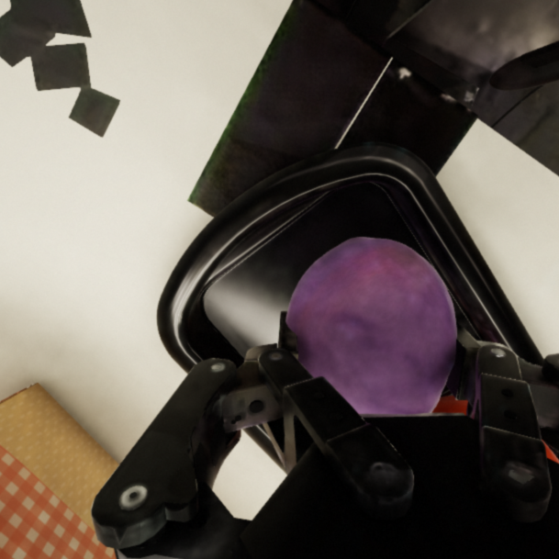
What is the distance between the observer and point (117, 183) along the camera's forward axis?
0.650 ft

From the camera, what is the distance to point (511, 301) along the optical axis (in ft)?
0.69

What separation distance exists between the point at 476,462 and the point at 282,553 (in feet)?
0.15

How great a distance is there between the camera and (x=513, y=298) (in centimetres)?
21.1

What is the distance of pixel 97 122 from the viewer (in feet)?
0.62

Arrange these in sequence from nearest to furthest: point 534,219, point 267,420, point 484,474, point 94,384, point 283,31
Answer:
point 484,474, point 267,420, point 283,31, point 534,219, point 94,384

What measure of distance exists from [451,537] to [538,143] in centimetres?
107.3

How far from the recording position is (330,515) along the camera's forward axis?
71mm

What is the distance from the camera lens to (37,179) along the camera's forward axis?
199mm

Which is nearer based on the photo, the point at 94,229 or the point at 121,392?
the point at 94,229

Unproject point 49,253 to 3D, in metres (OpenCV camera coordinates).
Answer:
(-0.126, -0.014, 0.212)

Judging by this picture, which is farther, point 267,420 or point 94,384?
point 94,384

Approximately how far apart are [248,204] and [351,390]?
0.09 metres

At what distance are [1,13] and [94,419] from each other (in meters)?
0.22

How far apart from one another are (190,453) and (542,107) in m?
1.09

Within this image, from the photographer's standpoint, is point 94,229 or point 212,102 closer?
point 212,102

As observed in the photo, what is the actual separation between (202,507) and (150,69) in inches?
7.17

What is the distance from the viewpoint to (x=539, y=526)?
6.6 cm

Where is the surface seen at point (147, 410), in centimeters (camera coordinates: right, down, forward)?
(-8.4, 8.4, 24.4)

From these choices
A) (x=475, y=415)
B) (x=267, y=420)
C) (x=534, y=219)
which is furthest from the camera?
(x=534, y=219)

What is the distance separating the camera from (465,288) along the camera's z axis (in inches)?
7.00

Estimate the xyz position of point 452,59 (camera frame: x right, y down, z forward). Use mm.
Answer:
(381, -484, 841)

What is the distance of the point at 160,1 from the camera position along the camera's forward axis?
0.564ft
